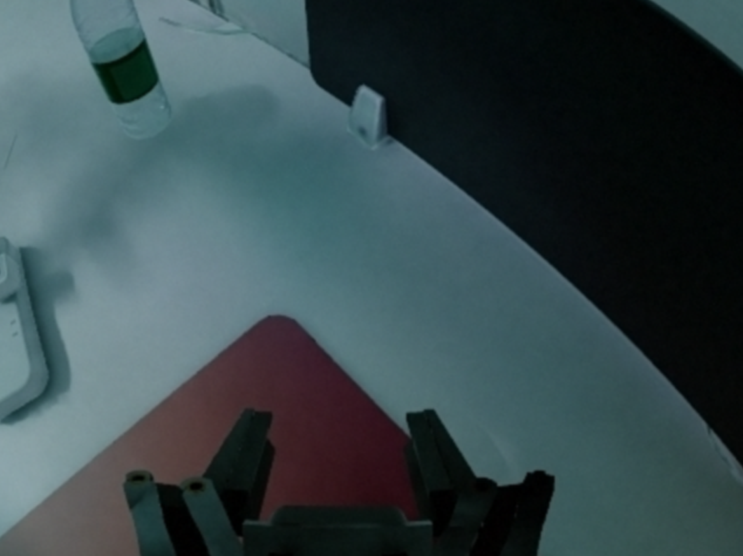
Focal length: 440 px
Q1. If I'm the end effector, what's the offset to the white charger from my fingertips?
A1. The move is 300 millimetres left, 46 millimetres up and 134 millimetres forward.

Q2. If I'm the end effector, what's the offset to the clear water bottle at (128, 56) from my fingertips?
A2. The move is 198 millimetres left, 240 millimetres up and 201 millimetres forward.

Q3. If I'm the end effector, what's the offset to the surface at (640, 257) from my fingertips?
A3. The move is 220 millimetres right, 64 millimetres up and 97 millimetres forward.

